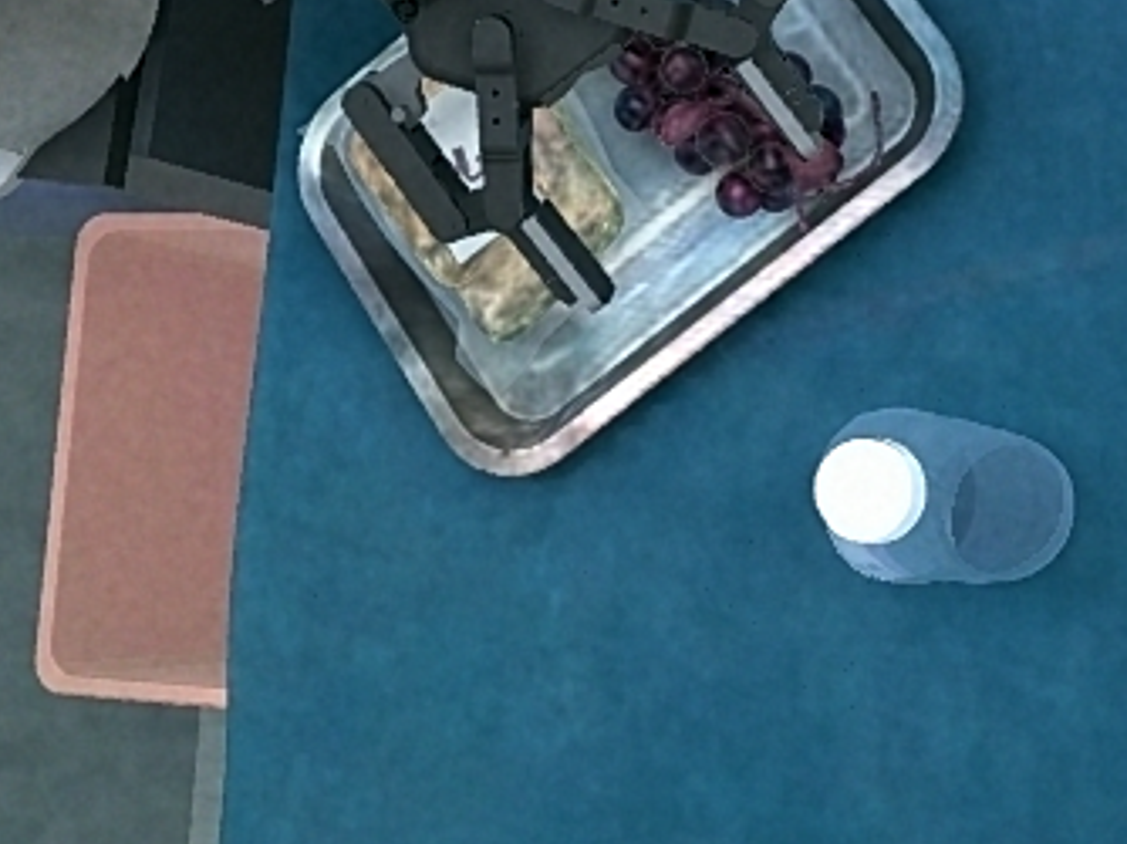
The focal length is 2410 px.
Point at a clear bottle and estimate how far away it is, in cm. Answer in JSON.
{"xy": [970, 501], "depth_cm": 75.3}
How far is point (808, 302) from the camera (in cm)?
94.4
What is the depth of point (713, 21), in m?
0.745
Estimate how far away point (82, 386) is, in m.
1.514
